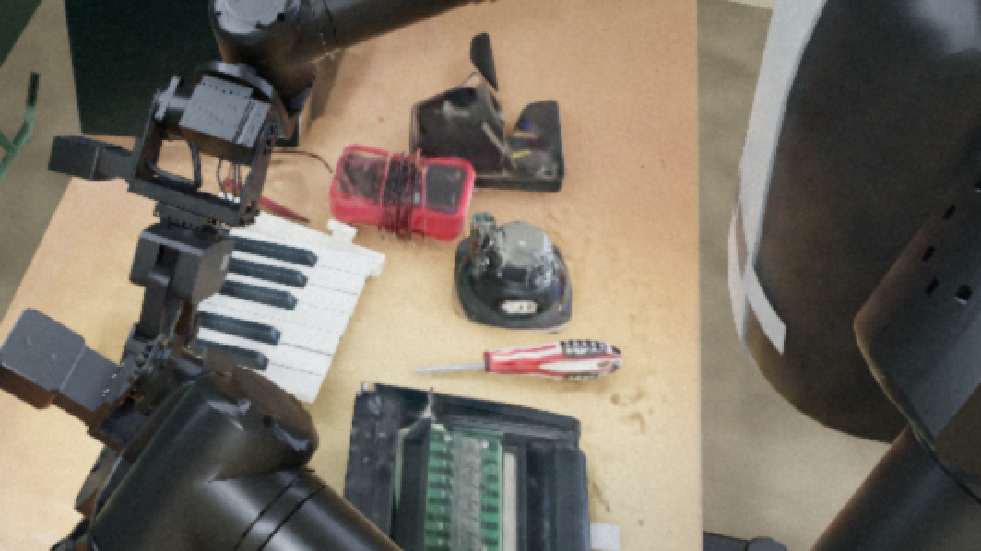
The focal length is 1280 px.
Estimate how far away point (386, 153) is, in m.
1.265
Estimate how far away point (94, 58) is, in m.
1.269
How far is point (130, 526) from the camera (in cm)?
67.8
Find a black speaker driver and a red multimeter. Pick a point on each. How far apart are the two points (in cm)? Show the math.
Black speaker driver: pixel (517, 266), depth ≈ 115.2 cm
Red multimeter: pixel (460, 177), depth ≈ 124.6 cm
Gap across the image ≈ 8.7 cm
Depth gap = 124.6 − 115.2 = 9.4 cm
Distance = √(gap across the image² + depth gap²) = √(8.7² + 9.4²) = 12.8 cm
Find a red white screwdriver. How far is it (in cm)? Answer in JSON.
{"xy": [555, 363], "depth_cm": 110.8}
